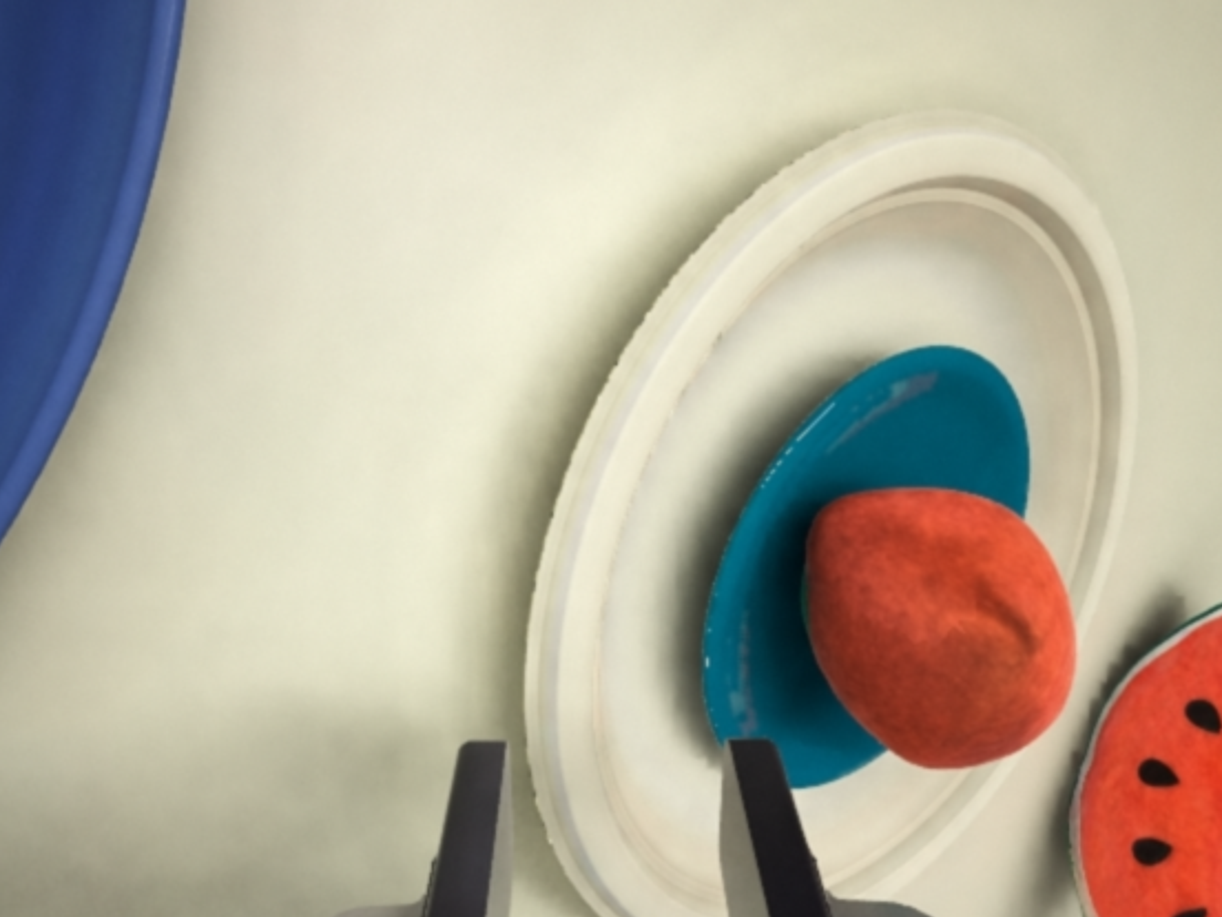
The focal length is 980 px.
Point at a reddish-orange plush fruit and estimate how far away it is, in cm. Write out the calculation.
Location: (906, 654)
Edges: (939, 489), (939, 768)
Span in pixels = 768 - 489 = 279 px
Real span: about 5.0 cm
Depth = focal length * real span / span in pixels = 980 * 5.0 / 279 = 17.6 cm
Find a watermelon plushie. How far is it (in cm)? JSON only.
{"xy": [1158, 878], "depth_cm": 28.9}
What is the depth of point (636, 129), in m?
0.156
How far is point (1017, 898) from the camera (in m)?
0.322
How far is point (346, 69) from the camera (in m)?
0.128
